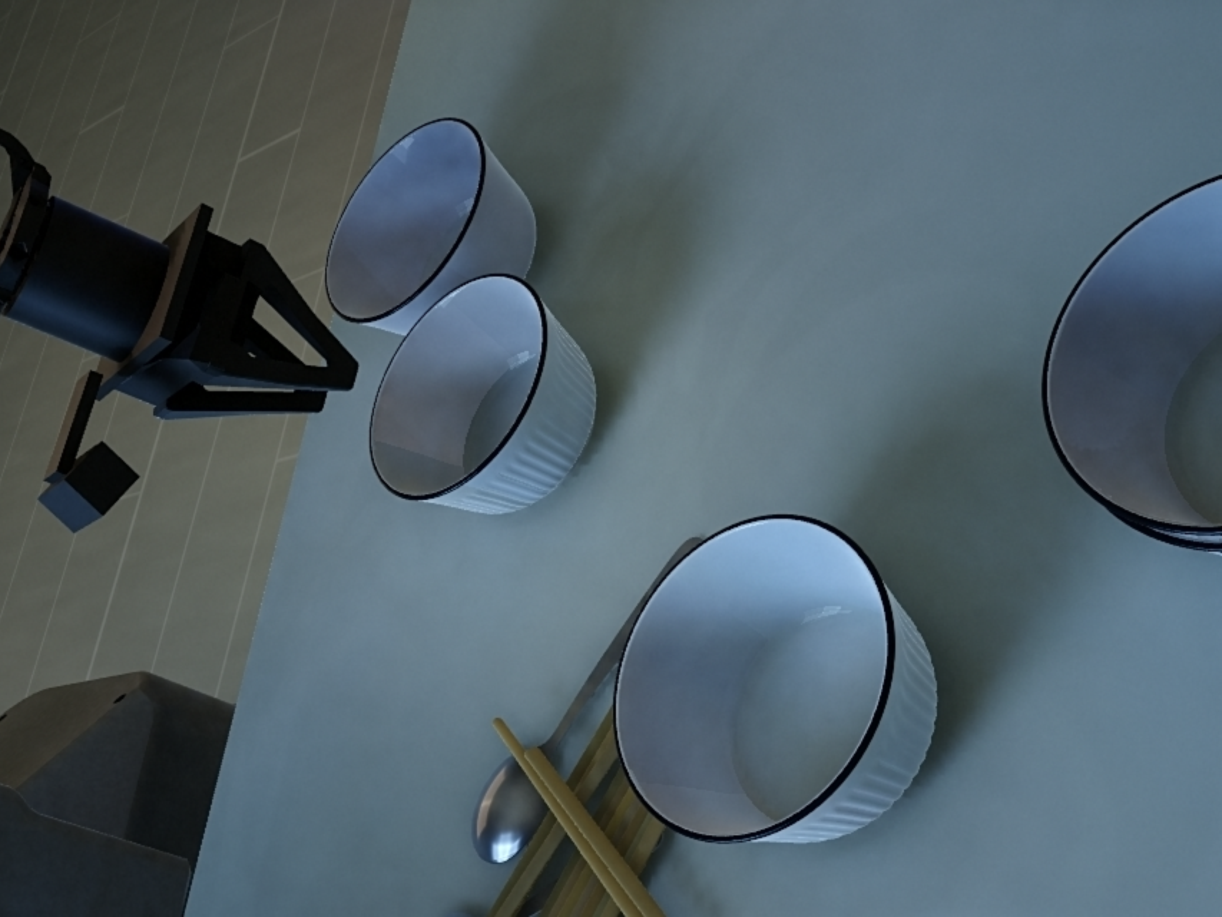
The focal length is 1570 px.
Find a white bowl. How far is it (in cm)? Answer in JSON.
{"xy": [474, 433], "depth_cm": 76.4}
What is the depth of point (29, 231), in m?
0.652
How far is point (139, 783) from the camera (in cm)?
114.0
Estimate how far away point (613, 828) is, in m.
0.599
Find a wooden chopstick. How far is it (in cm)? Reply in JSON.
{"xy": [547, 774], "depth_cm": 62.3}
